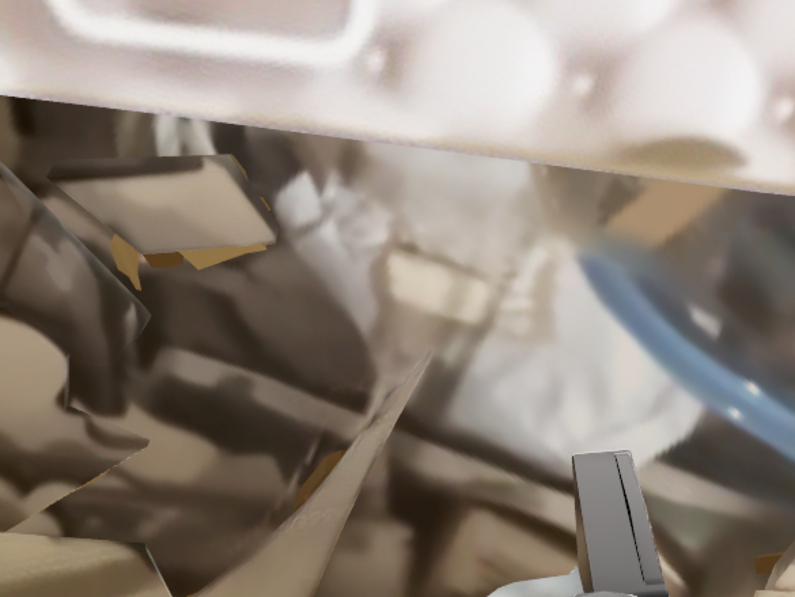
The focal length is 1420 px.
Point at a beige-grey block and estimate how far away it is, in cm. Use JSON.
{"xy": [167, 220], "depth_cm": 88.2}
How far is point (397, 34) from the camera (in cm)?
35.3
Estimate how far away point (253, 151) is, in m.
1.007
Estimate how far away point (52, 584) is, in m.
0.735
